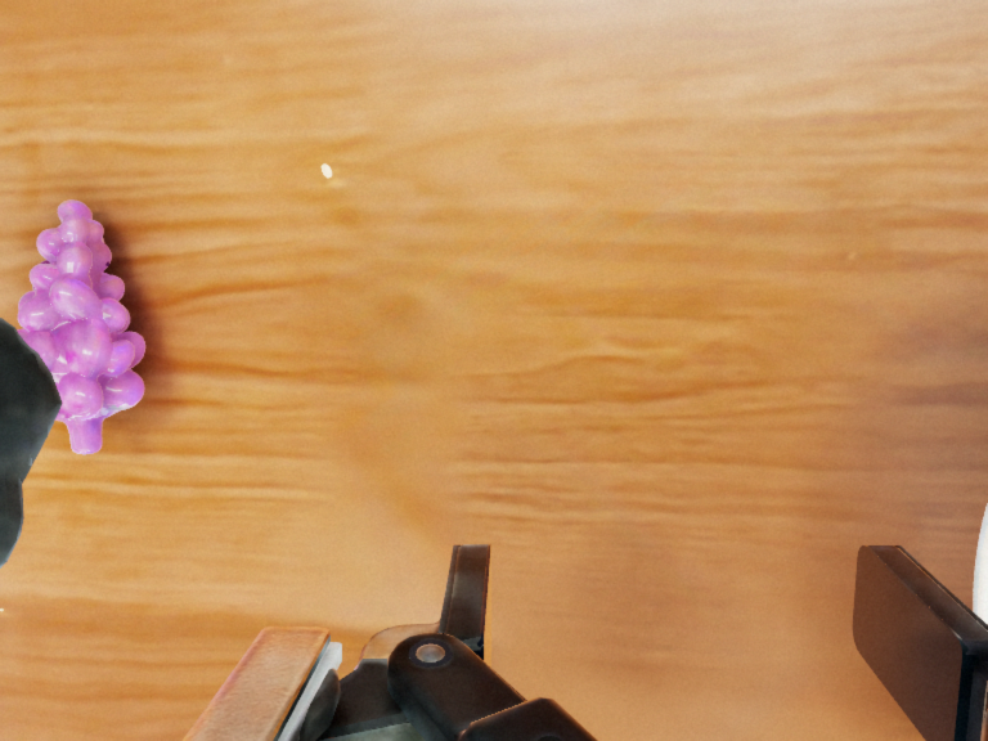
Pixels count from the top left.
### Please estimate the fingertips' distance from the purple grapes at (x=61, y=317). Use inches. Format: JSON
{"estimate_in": 8.2}

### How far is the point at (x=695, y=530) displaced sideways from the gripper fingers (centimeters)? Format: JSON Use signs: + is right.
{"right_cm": 3.0}

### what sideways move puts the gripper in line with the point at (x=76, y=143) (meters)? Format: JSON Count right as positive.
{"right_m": -0.183}

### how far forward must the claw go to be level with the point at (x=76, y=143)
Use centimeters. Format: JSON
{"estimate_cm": 13.4}

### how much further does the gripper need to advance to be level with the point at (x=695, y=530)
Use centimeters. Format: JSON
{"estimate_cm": 10.1}

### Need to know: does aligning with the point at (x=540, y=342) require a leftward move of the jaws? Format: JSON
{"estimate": true}

